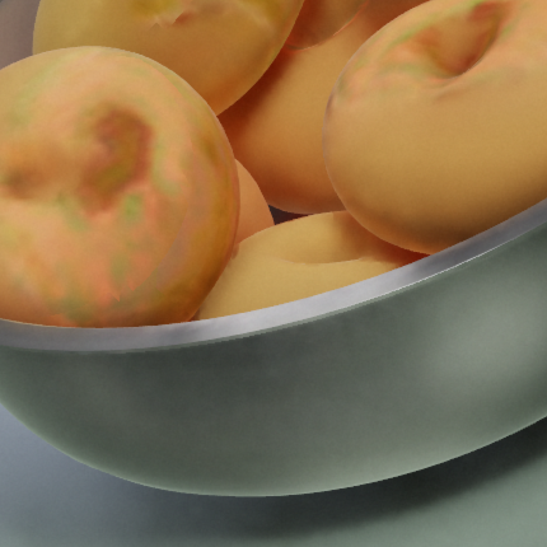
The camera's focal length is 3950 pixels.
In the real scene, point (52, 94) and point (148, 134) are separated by 1 in, point to point.
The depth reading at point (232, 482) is 40 in.
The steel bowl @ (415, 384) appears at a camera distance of 38 in.
